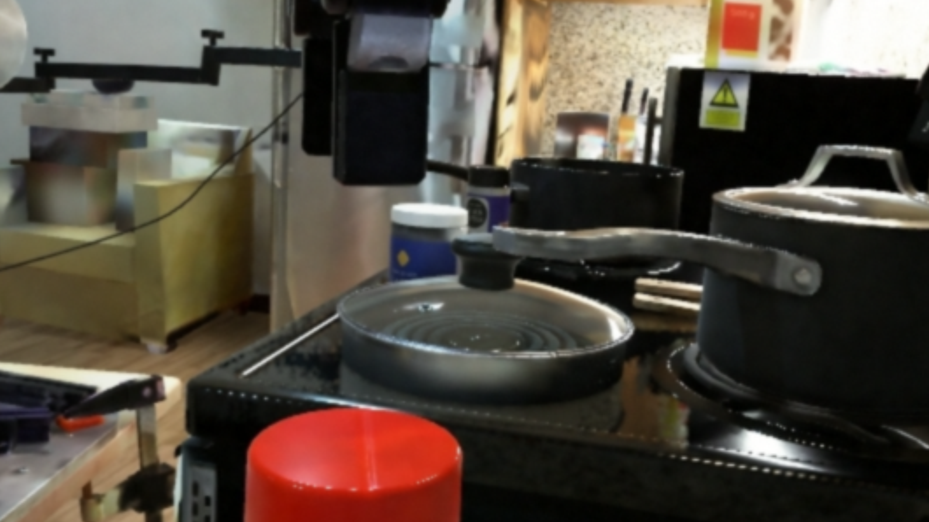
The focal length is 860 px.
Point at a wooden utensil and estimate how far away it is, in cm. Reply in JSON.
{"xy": [658, 307], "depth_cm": 75.2}
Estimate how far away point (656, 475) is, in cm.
44.7
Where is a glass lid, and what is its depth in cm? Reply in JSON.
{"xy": [553, 338], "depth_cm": 53.0}
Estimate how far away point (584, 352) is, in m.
0.522
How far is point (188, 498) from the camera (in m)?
0.526
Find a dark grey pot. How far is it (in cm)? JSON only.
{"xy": [791, 282], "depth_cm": 50.3}
